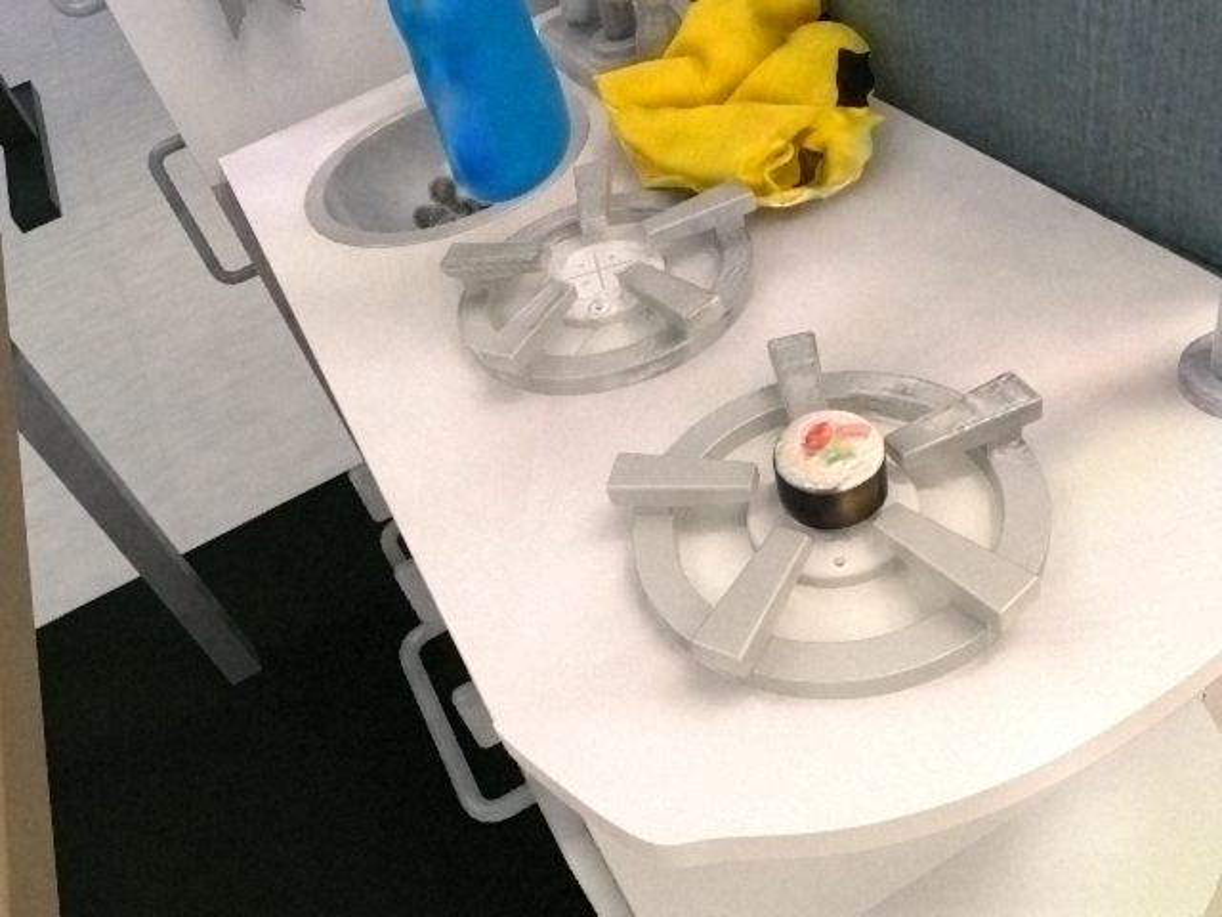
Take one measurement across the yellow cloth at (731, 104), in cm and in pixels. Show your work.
Physical size ≈ 12.5 cm
Edge pixels: (603, 104), (868, 104)
Size in pixels = 868 - 603 = 265 px
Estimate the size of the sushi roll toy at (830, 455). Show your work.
Physical size ≈ 3.8 cm
Edge pixels: (830, 411), (830, 534)
Size in pixels = 534 - 411 = 123 px
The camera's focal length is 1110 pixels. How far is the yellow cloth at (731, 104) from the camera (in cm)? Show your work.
Depth = focal length * physical size / size in pixels = 1110 * 12.5 / 265 = 52.4 cm
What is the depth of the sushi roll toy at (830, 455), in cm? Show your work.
Depth = focal length * physical size / size in pixels = 1110 * 3.8 / 123 = 34.3 cm
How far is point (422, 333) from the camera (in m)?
0.490
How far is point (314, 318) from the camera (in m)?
0.521
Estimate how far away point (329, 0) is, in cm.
65.4
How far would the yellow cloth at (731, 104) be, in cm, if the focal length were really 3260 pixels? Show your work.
Depth = focal length * physical size / size in pixels = 3260 * 12.5 / 265 = 153.8 cm
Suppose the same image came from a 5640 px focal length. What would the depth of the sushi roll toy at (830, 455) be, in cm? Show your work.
Depth = focal length * physical size / size in pixels = 5640 * 3.8 / 123 = 174.2 cm
